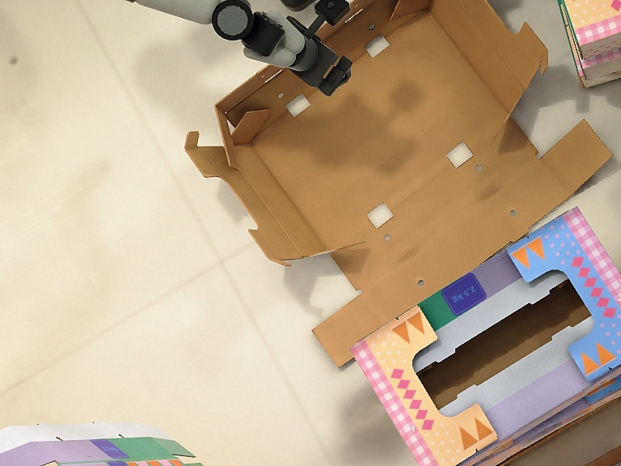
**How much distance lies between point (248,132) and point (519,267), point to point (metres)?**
0.6 m

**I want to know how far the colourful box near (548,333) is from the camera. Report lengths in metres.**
3.6 m

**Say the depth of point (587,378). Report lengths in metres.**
3.4 m

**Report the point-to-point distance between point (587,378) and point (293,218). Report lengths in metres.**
0.7 m

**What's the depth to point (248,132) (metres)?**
3.9 m

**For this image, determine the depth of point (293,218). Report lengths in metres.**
3.9 m

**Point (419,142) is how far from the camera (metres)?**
3.9 m

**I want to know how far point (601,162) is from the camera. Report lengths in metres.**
3.8 m

